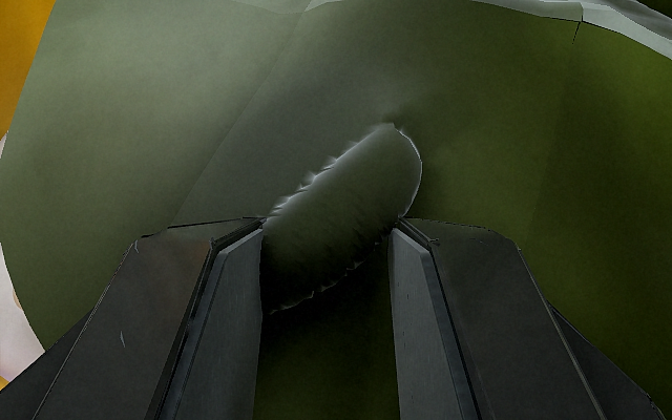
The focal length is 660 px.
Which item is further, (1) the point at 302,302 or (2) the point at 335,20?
(2) the point at 335,20

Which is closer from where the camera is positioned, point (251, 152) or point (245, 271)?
point (245, 271)

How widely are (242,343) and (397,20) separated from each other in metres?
0.077

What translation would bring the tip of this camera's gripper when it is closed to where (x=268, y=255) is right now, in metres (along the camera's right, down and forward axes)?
(-0.007, 0.002, -0.010)

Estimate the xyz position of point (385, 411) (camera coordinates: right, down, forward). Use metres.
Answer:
(0.006, 0.026, 0.086)

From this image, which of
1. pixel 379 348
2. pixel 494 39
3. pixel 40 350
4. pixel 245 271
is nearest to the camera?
pixel 245 271

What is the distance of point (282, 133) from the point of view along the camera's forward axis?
4.24 inches

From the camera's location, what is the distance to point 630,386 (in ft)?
0.163

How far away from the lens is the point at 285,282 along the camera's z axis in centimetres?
7.7

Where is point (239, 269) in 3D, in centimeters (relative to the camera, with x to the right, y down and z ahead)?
(-0.9, 0.6, 6.3)

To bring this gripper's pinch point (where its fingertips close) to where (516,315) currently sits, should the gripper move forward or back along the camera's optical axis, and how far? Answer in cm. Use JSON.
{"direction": "back", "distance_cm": 4.1}

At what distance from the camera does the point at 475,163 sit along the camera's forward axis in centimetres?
9.8

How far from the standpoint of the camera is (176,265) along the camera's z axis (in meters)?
0.053

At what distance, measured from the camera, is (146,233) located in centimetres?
9.9

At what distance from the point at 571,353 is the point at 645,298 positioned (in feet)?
0.193

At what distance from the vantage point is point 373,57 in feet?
0.382

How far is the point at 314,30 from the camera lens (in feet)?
0.433

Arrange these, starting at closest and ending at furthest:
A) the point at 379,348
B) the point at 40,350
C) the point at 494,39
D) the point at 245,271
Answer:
1. the point at 245,271
2. the point at 379,348
3. the point at 494,39
4. the point at 40,350

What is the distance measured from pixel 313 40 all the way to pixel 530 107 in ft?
0.152

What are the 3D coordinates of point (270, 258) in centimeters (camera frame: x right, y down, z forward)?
(-0.8, 0.6, 7.7)

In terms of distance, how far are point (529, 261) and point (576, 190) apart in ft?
0.051

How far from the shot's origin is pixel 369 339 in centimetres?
8.9

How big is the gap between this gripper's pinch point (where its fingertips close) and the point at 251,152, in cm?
2.6

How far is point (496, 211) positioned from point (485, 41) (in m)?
0.034

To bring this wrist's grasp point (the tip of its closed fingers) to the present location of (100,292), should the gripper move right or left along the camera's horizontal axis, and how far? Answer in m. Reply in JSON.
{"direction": "left", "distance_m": 0.034}

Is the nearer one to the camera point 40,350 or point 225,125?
point 225,125
